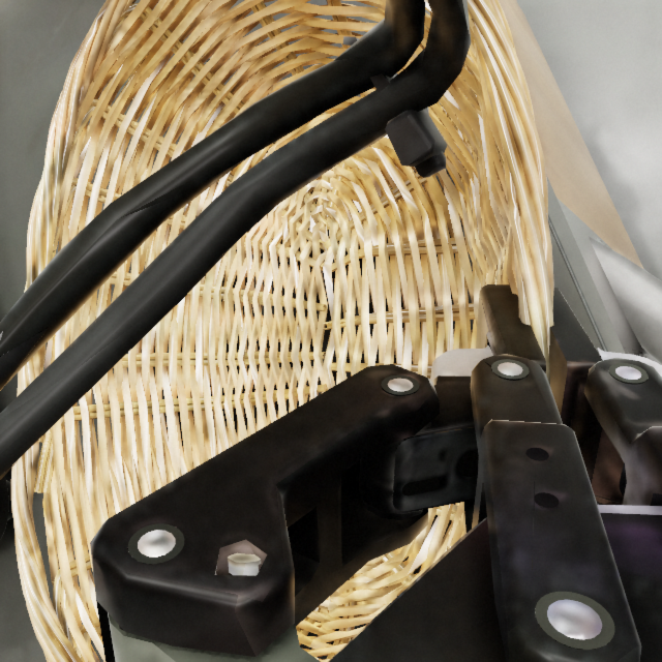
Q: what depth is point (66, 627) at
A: Along the camera's viewing axis, point (66, 627) is 21.4 cm out.
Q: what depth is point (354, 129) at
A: Along the camera's viewing axis, point (354, 129) is 7.6 cm out.
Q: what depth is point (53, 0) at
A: Along the camera's viewing axis, point (53, 0) is 32.3 cm out.
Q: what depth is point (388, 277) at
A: Along the camera's viewing axis, point (388, 277) is 21.6 cm out.
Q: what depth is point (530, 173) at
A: Along the camera's viewing axis, point (530, 173) is 14.7 cm out.
